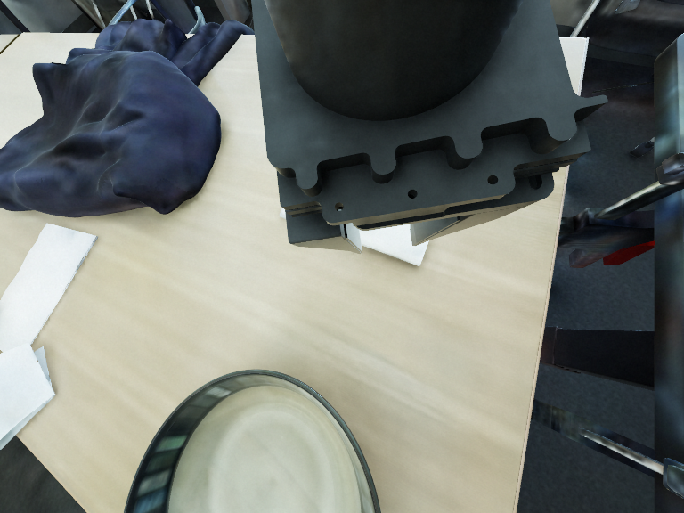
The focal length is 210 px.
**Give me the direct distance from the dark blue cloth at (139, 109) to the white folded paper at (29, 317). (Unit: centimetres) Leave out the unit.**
35.5

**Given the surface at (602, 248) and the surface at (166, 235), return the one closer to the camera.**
surface at (602, 248)

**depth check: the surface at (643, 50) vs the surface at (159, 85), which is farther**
surface at (643, 50)

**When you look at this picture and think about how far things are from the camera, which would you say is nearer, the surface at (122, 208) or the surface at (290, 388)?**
surface at (290, 388)

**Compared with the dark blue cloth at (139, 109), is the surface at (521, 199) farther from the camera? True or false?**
false

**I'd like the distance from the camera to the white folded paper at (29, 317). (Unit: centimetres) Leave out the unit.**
31.7

